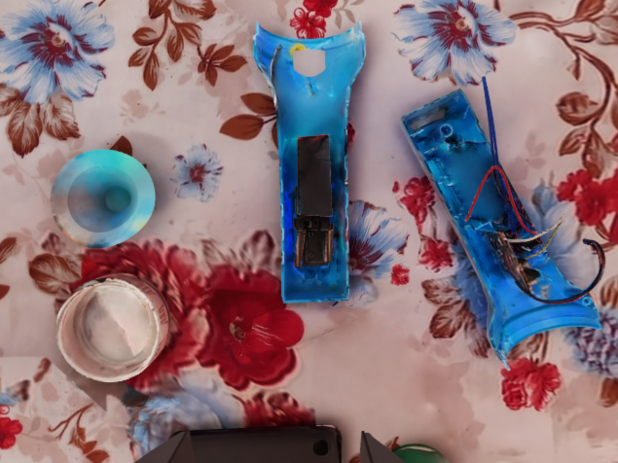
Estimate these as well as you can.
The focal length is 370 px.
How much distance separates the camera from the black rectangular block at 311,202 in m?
about 0.193 m
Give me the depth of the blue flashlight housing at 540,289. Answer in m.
about 0.221 m
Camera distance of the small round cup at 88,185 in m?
about 0.207 m
